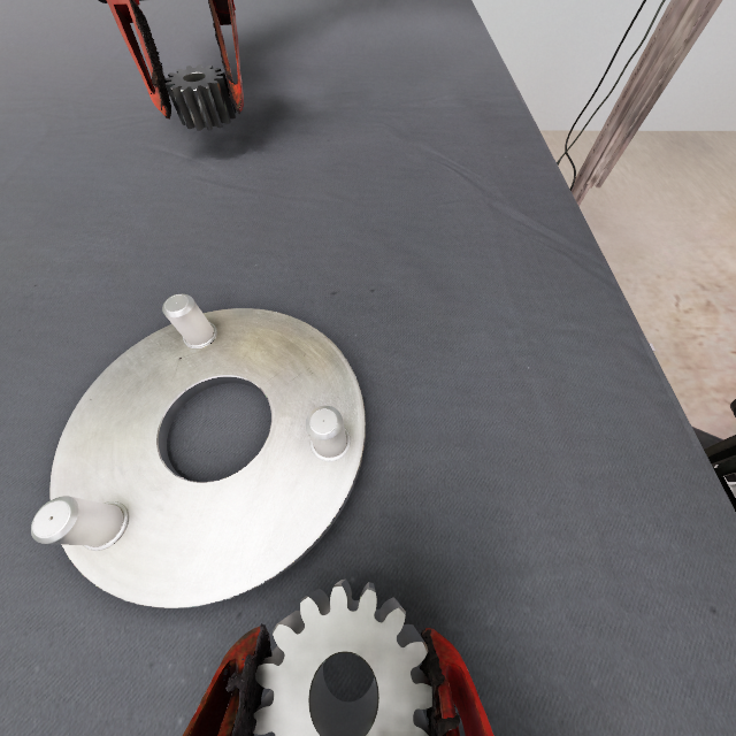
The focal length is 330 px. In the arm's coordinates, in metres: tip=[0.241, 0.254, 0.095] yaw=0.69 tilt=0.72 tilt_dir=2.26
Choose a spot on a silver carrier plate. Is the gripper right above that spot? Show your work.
Silver carrier plate: pixel (163, 530)
Where the gripper would land: (353, 624)
Gap right in the image ≈ -0.075 m
Gap up in the image ≈ 0.031 m
Image right, in the arm's axes = (cos(yaw), sin(yaw)) = (cos(0.69), sin(0.69)) = (0.771, 0.637)
Image up, in the arm's axes = (-sin(yaw), cos(yaw)) = (-0.637, 0.771)
Move = gap right × image right + gap up × image up = -0.075 × (0.771, 0.637) + 0.031 × (-0.637, 0.771) = (-0.078, -0.024) m
New position = tip + move = (0.241, 0.254) + (-0.078, -0.024) = (0.163, 0.230) m
Length of the move = √((-0.078)² + (-0.024)²) = 0.082 m
Lined up (within 0.02 m)? 0.082 ≥ 0.02, so no
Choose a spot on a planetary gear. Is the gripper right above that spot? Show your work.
Planetary gear: pixel (205, 106)
Where the gripper would land: (353, 624)
Gap right in the image ≈ -0.112 m
Gap up in the image ≈ 0.307 m
Image right, in the arm's axes = (cos(yaw), sin(yaw)) = (cos(0.69), sin(0.69)) = (0.771, 0.637)
Image up, in the arm's axes = (-sin(yaw), cos(yaw)) = (-0.637, 0.771)
Move = gap right × image right + gap up × image up = -0.112 × (0.771, 0.637) + 0.307 × (-0.637, 0.771) = (-0.282, 0.165) m
New position = tip + move = (0.241, 0.254) + (-0.282, 0.165) = (-0.041, 0.419) m
Length of the move = √((-0.282)² + 0.165²) = 0.327 m
Lined up (within 0.02 m)? 0.327 ≥ 0.02, so no
